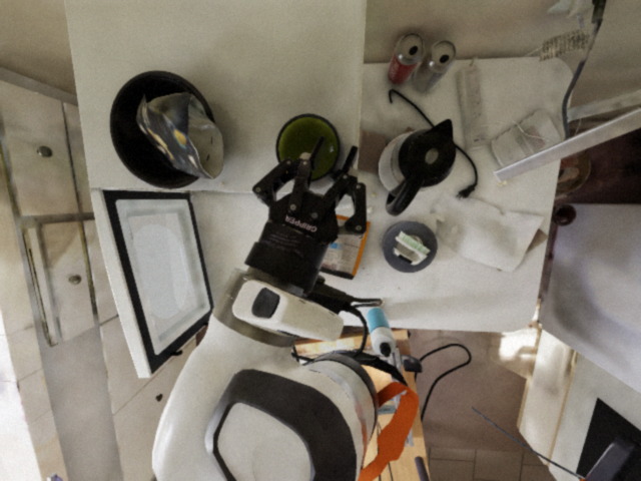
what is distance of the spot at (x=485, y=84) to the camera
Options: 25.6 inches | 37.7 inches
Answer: 25.6 inches
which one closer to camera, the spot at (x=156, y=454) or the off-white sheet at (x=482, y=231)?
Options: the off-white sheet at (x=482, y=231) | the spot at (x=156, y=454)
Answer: the spot at (x=156, y=454)
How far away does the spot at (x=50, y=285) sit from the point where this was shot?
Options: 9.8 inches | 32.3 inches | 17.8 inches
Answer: 32.3 inches
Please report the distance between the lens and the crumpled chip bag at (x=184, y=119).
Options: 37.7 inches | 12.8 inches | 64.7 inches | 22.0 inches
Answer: 12.8 inches
